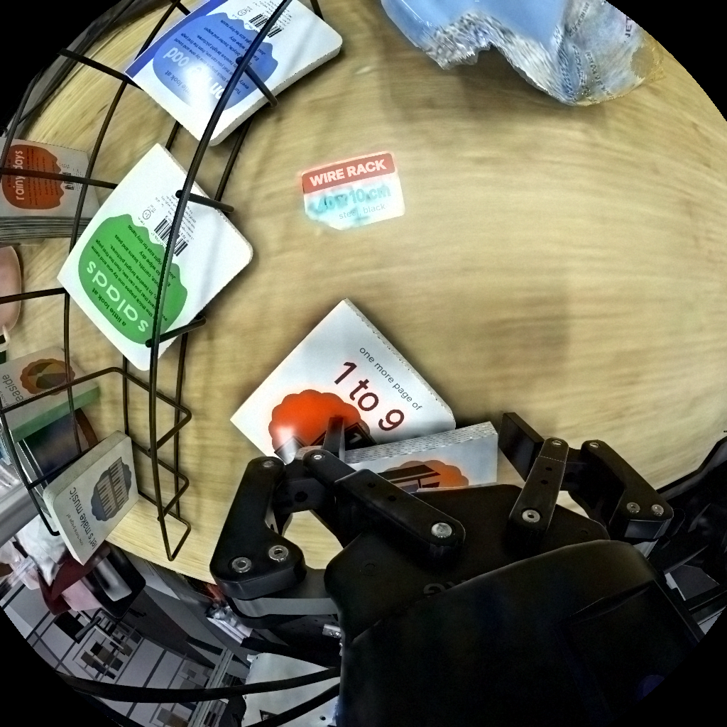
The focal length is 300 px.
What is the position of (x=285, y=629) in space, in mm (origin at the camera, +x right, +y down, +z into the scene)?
(-126, 426, 337)

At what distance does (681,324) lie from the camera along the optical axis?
0.405 feet

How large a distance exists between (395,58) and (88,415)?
386mm

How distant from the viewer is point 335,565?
0.202 ft

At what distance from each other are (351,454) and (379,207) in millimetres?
127

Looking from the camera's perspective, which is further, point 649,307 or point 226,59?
point 649,307

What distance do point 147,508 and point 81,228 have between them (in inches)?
10.77

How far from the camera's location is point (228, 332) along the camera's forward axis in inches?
6.48

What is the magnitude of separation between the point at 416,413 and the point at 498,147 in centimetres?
14.8

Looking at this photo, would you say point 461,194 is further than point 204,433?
No

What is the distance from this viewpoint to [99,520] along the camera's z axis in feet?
0.514

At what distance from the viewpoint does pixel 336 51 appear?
0.102 m

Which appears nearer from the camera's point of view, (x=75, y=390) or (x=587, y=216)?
(x=587, y=216)

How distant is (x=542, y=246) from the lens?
0.130 meters

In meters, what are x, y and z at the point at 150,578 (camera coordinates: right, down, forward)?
(-0.842, 0.850, 0.761)

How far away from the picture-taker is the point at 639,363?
0.449 ft

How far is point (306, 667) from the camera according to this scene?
258mm
